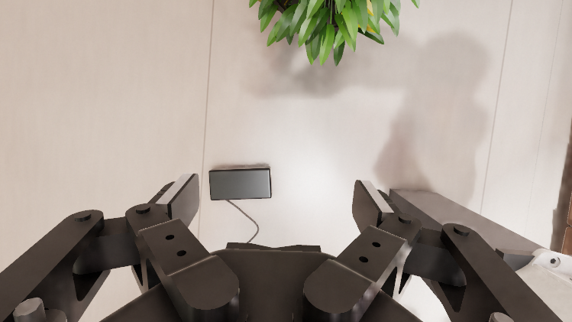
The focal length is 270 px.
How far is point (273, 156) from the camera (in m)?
0.821
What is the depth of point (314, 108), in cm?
80.8
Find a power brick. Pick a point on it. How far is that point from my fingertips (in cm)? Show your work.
Where the fingertips would meet: at (276, 189), depth ~ 15.7 cm
Power brick: at (220, 180), depth ~ 78.8 cm
Forward = object depth - fingertip depth = 78.8 - 15.7 = 63.1 cm
Right of the fingertips ~ -18.4 cm
Down from the fingertips ~ 8.8 cm
Straight-line distance = sqrt(forward**2 + right**2 + down**2) = sqrt(63.1**2 + (-18.4)**2 + 8.8**2) = 66.3 cm
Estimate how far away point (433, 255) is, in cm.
10.0
